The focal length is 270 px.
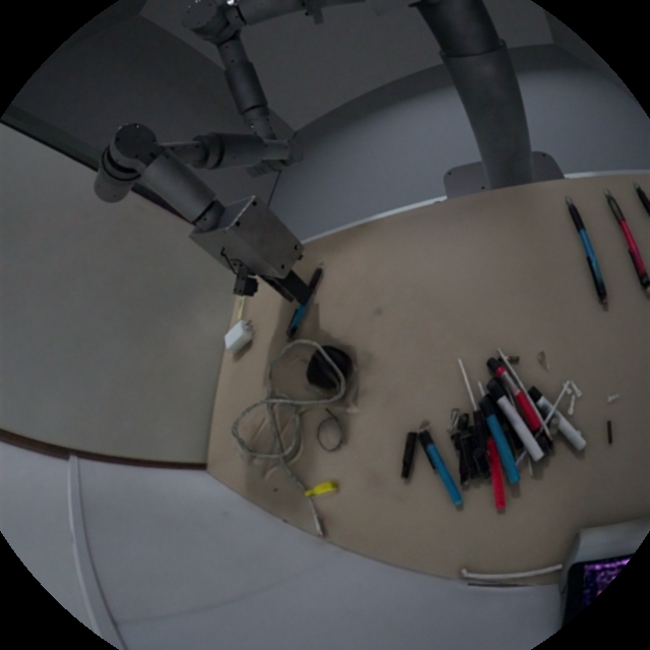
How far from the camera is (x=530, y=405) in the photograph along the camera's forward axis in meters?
0.174

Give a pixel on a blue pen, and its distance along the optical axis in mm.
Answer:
(572, 210), 185 mm

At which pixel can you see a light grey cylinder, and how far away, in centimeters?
[570, 433], 14.2 centimeters

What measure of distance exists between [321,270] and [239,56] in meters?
0.506

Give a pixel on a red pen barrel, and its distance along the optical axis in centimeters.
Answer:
[494, 363], 21.1 centimeters

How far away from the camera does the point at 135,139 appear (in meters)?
0.173

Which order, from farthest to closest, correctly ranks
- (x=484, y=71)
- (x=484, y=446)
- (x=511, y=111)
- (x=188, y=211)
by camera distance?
(x=511, y=111) → (x=484, y=71) → (x=188, y=211) → (x=484, y=446)

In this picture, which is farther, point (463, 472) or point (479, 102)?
point (479, 102)

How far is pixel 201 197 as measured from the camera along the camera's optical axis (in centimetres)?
23.6

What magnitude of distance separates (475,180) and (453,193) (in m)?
0.111

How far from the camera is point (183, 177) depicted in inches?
8.46

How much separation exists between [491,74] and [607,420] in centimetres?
60.1

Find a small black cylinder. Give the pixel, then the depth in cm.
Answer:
[407, 450], 23.6 cm

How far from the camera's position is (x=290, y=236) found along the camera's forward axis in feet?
0.882

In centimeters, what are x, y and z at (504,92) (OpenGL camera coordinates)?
(37.0, 48.0, -30.4)

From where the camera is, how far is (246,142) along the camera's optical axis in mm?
324

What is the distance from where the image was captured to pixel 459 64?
0.292m

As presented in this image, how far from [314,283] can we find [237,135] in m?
0.264

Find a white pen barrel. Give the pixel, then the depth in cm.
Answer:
[496,389], 19.5 cm

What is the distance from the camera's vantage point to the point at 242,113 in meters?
0.427

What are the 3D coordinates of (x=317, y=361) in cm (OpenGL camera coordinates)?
(-0.9, -4.4, -32.5)

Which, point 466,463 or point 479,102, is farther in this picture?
point 479,102
